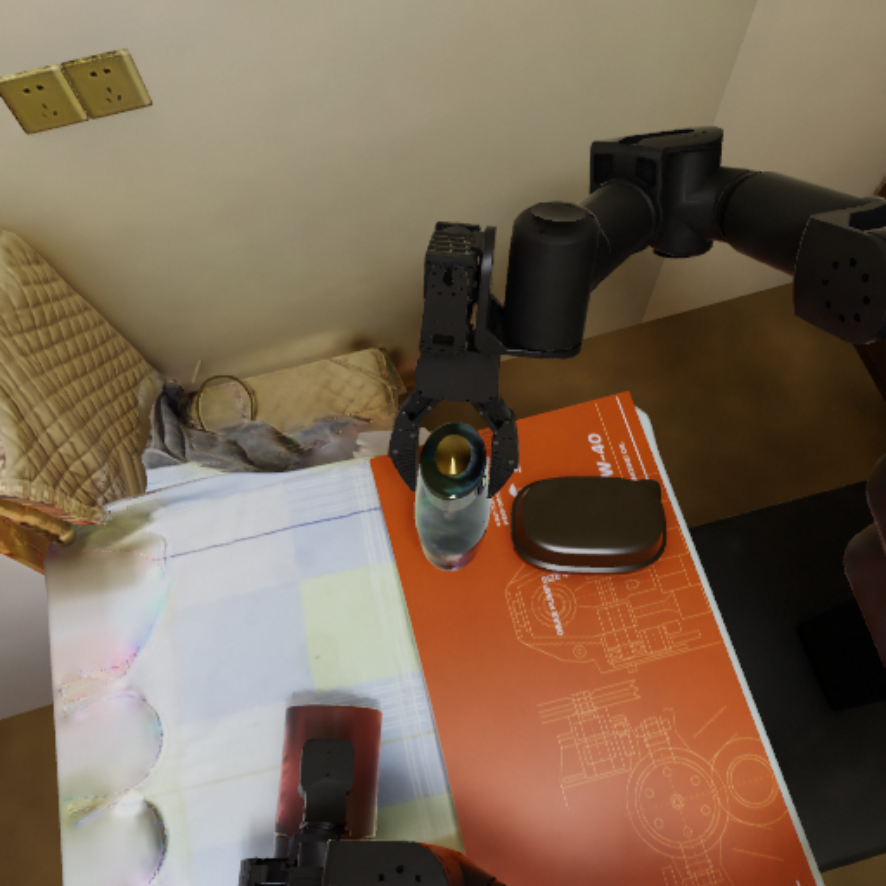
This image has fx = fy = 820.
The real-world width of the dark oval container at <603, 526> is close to 124mm.
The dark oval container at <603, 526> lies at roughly 1003mm from the camera.
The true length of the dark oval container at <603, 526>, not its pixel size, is 191mm.
